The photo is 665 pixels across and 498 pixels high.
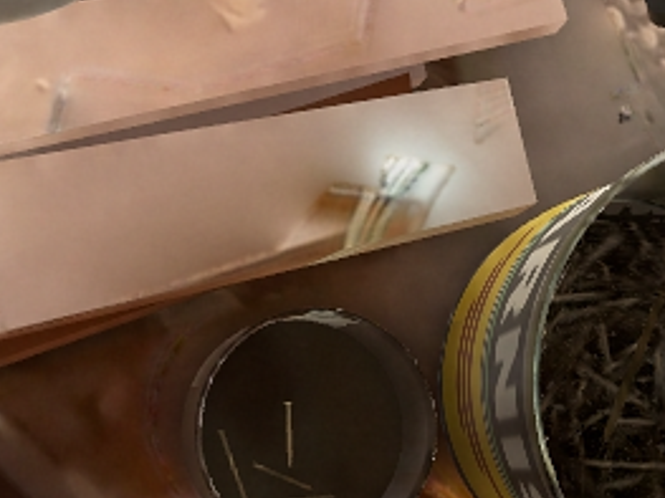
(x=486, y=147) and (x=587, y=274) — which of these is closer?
(x=486, y=147)

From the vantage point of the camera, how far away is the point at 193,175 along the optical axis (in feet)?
1.762

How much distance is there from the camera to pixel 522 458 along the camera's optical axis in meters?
0.436

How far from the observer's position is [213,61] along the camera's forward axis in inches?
22.18

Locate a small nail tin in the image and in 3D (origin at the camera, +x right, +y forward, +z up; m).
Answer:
(357, 418), at (0.011, 0.586, -0.074)

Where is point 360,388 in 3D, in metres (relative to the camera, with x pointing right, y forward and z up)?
(0.012, 0.588, -0.061)

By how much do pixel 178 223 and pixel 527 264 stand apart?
0.144 meters

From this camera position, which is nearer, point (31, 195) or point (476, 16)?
point (31, 195)

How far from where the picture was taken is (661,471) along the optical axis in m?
0.565

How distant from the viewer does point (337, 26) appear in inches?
22.39

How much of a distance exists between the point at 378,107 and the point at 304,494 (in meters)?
0.169

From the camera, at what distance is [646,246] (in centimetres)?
58.0

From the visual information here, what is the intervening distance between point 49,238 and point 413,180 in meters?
0.145

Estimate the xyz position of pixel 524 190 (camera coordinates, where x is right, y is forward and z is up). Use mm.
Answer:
(77, 536, 23)

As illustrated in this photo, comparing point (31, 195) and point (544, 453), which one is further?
point (31, 195)

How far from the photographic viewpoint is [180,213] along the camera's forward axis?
21.01 inches

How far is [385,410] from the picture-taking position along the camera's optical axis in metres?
0.587
